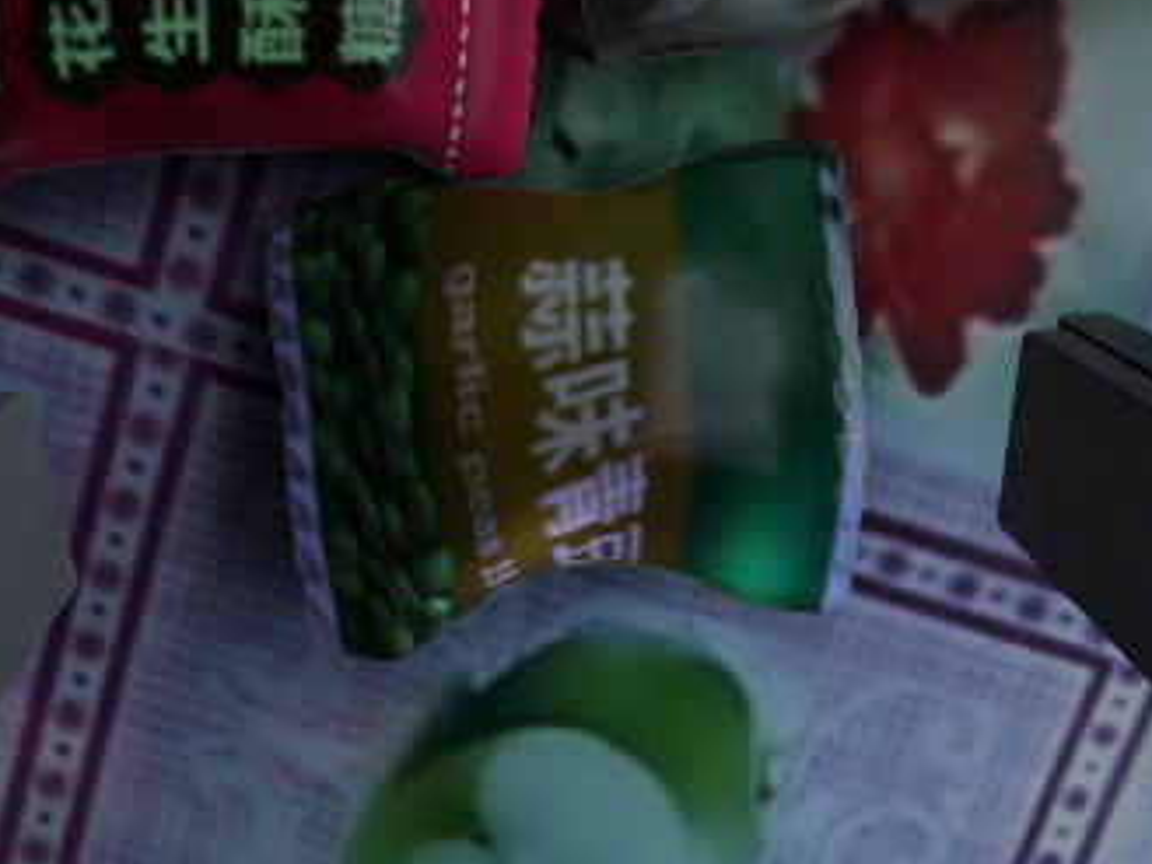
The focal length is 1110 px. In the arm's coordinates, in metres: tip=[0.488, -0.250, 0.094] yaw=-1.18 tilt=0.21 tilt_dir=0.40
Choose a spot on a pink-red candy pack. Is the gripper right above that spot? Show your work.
Pink-red candy pack: at (29, 71)
Where the gripper would land: (532, 426)
Offset right in the picture ≈ -0.046 m
Offset up in the picture ≈ 0.036 m
Picture right, in the arm's axes = (cos(yaw), sin(yaw)) = (cos(-1.18), sin(-1.18)) = (0.381, -0.925)
Picture up, in the arm's axes = (-sin(yaw), cos(yaw)) = (0.925, 0.381)
Move = offset right * picture right + offset up * picture up = -0.046 * (0.381, -0.925) + 0.036 * (0.925, 0.381) = (0.016, 0.056) m
New position = tip + move = (0.488, -0.250) + (0.016, 0.056) = (0.504, -0.194) m
Length of the move = sqrt(0.016^2 + 0.056^2) = 0.058 m
Lined up (within 0.02 m)? 0.058 >= 0.02, so no
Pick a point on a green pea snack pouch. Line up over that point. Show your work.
Green pea snack pouch: at (484, 327)
Where the gripper would land: (532, 426)
Offset right in the picture ≈ -0.003 m
Offset up in the picture ≈ 0.010 m
Picture right, in the arm's axes = (cos(yaw), sin(yaw)) = (cos(-1.18), sin(-1.18)) = (0.381, -0.925)
Picture up, in the arm's axes = (-sin(yaw), cos(yaw)) = (0.925, 0.381)
Move = offset right * picture right + offset up * picture up = -0.003 * (0.381, -0.925) + 0.010 * (0.925, 0.381) = (0.008, 0.007) m
New position = tip + move = (0.488, -0.250) + (0.008, 0.007) = (0.496, -0.243) m
Length of the move = sqrt(0.008^2 + 0.007^2) = 0.011 m
Lined up already (within 0.02 m)? 0.011 < 0.02, so yes
